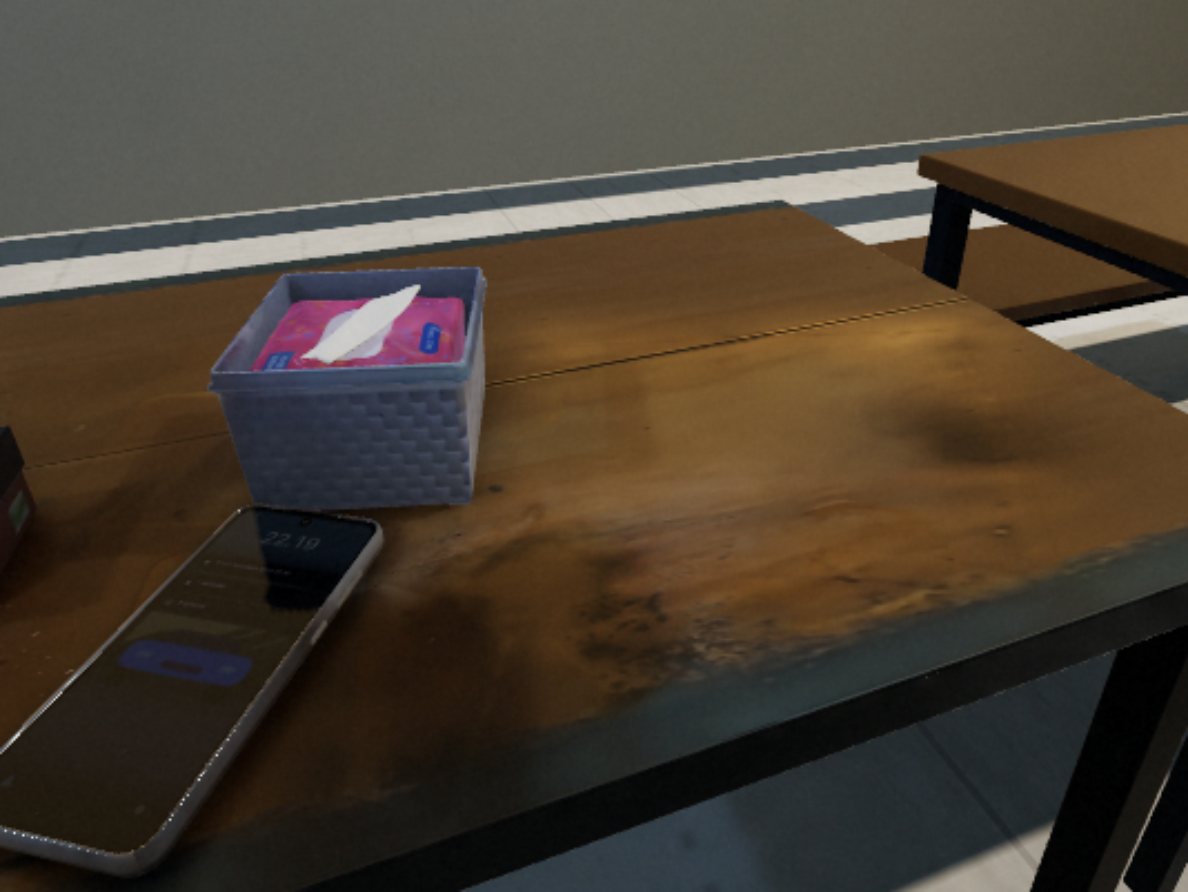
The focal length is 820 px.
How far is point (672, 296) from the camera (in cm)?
68.9
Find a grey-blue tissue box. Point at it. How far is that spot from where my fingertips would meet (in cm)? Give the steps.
Where the fingertips would meet: pixel (577, 879), depth ≈ 14.5 cm
Grey-blue tissue box: pixel (426, 443), depth ≈ 42.0 cm
Ahead = object depth - fingertip depth = 42.0 - 14.5 = 27.5 cm
Right of the fingertips ≈ -9.0 cm
Down from the fingertips ≈ -4.3 cm
Distance = √(ahead² + right² + down²) = √(27.5² + (-9.0)² + (-4.3)²) = 29.3 cm
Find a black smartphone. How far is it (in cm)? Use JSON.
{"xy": [123, 726], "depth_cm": 30.7}
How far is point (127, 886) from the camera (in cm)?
26.6
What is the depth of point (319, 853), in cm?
27.5
